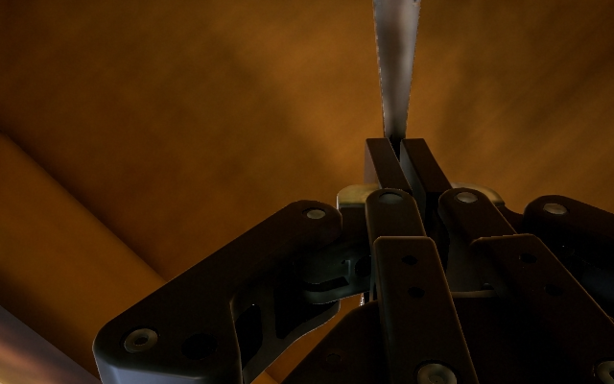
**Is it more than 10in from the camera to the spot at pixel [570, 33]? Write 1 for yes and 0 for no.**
1

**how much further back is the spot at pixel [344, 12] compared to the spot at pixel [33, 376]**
5.5in

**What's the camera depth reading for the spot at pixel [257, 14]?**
10.7in

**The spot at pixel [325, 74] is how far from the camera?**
11.5in

